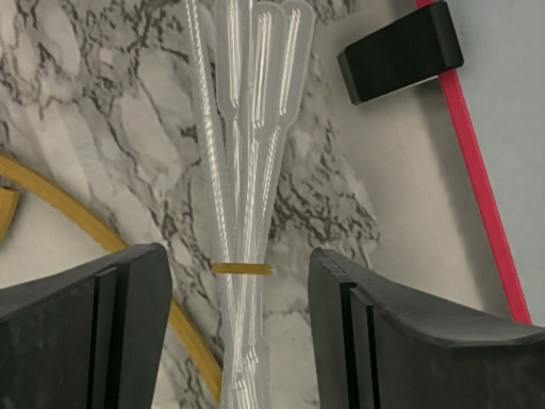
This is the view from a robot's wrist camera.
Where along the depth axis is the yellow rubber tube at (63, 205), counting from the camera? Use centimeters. 16.5 centimeters.
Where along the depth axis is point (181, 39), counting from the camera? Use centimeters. 16.6 centimeters.
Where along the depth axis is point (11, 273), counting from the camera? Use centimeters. 17.5 centimeters.
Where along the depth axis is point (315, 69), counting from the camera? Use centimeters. 16.7 centimeters.
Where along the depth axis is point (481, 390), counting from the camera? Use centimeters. 3.3 centimeters.
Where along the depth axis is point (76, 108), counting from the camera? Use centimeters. 16.9 centimeters.
